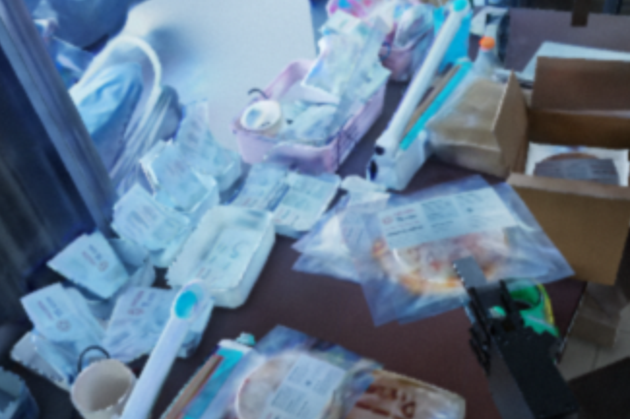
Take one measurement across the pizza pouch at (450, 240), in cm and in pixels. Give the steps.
True size: about 19.6 cm
Edge pixels: (354, 267), (517, 222)
Size in pixels = sqrt((517 - 354)^2 + (267 - 222)^2) = 169 px
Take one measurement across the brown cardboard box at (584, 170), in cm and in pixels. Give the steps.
True size: about 34.3 cm
Edge pixels: (579, 279), (590, 58)
Size in pixels = sqrt((590 - 579)^2 + (279 - 58)^2) = 221 px
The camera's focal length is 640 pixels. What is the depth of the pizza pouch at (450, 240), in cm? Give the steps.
Distance = focal length * true size / size in pixels = 640 * 19.6 / 169 = 74.2 cm
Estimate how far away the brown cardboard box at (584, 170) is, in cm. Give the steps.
Distance = focal length * true size / size in pixels = 640 * 34.3 / 221 = 99.3 cm
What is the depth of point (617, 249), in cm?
95.7
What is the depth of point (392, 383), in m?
0.849
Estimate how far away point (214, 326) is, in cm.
107.6
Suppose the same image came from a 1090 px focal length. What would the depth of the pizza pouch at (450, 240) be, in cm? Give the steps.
Distance = focal length * true size / size in pixels = 1090 * 19.6 / 169 = 126.4 cm
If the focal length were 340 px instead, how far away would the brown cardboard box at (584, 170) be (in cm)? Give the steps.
Distance = focal length * true size / size in pixels = 340 * 34.3 / 221 = 52.8 cm
